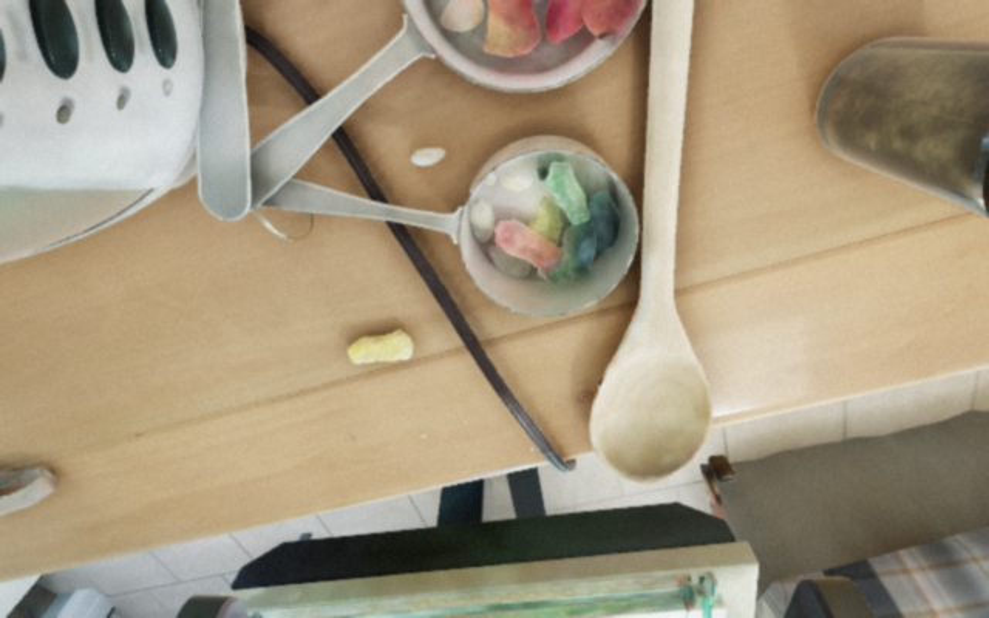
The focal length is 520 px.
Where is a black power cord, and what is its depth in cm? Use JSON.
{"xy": [431, 285], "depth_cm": 19.9}
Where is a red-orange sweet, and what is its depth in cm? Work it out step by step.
Position in the image: (515, 243)
Edge pixels: (496, 226), (549, 260)
Span in the image = √((549 - 496)² + (260 - 226)²) = 63 px
Physical span ≈ 2.5 cm
Depth = focal length · physical span / span in the image = 520 · 2.5 / 63 = 20.6 cm
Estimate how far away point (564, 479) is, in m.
1.519
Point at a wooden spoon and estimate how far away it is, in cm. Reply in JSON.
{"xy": [640, 402], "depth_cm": 23.5}
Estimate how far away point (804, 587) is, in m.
0.079
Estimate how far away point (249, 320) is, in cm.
22.9
